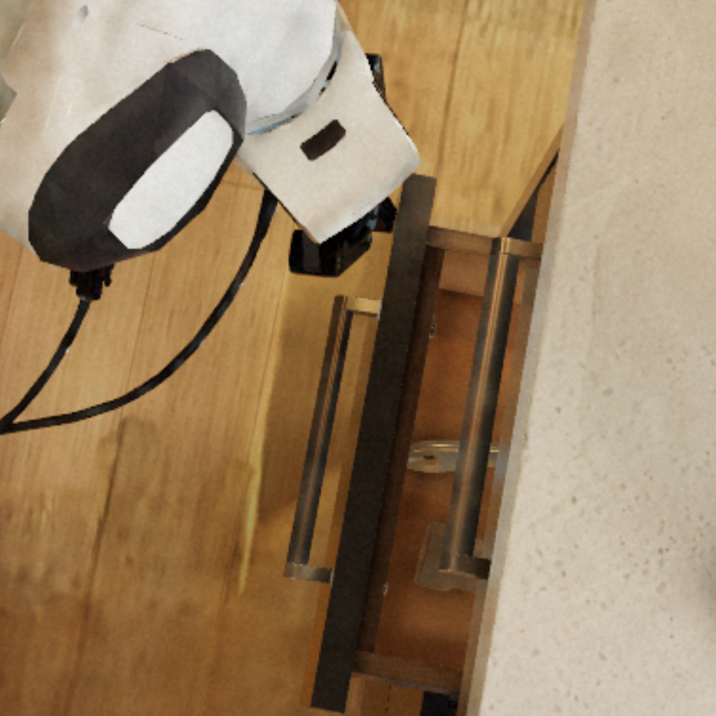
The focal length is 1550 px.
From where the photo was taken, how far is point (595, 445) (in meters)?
0.681

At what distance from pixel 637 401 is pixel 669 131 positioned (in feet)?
0.414

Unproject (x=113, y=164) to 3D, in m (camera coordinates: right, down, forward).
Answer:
(-0.096, -0.076, 0.613)

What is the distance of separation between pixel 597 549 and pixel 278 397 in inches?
37.57

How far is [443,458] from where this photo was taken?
973 millimetres

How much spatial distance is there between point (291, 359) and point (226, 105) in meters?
0.983

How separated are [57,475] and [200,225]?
30.2cm

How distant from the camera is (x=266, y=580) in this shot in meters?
1.564

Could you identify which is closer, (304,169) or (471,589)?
(304,169)

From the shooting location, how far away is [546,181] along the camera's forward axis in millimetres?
886

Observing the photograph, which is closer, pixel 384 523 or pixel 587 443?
pixel 587 443

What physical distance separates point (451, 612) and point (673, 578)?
0.316m

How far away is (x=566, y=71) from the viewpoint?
1.710 metres

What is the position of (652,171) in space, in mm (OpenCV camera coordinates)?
(133, -84, 710)

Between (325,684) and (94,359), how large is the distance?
2.686 ft

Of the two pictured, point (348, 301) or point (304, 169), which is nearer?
point (304, 169)

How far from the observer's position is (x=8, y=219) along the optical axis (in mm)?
633

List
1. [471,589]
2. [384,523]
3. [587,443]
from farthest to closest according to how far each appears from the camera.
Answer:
[471,589], [384,523], [587,443]

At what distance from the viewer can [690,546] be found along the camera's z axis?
0.674 m

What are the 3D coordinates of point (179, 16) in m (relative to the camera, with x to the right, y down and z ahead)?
(-0.069, -0.132, 0.609)

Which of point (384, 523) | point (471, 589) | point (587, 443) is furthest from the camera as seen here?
point (471, 589)

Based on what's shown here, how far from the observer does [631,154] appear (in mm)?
711

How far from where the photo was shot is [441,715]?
3.257 ft
